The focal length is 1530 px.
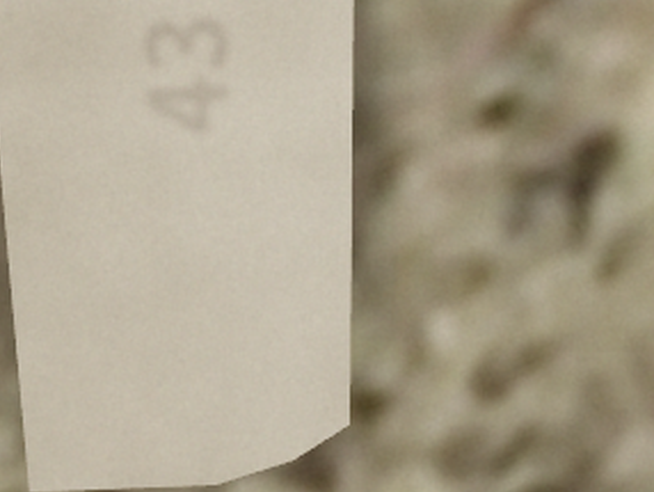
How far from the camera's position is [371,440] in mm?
140

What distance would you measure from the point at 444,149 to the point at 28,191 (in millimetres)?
38

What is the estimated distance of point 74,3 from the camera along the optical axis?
0.330ft

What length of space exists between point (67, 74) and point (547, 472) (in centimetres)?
6.4

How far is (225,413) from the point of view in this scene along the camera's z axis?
4.55 inches

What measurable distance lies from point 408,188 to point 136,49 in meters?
0.034

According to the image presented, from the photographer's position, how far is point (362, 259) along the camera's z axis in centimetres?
13.2

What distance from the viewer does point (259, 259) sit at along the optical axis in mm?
110

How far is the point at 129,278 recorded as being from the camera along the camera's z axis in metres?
0.110

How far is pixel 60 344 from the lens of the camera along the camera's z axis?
112 mm

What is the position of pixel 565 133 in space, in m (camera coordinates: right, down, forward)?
(0.020, -0.009, 0.128)

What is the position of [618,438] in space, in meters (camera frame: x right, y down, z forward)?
(0.026, 0.017, 0.142)

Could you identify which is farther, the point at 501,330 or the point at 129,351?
the point at 501,330

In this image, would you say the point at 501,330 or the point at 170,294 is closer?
the point at 170,294

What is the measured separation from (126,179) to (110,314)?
11mm

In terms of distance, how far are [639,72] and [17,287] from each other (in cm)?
5.4

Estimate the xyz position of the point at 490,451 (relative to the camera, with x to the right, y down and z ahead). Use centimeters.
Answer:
(1.5, 1.9, 14.1)

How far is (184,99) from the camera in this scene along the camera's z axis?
0.104 meters

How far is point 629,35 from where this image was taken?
12.5cm

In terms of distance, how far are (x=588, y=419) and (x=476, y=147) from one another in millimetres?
29
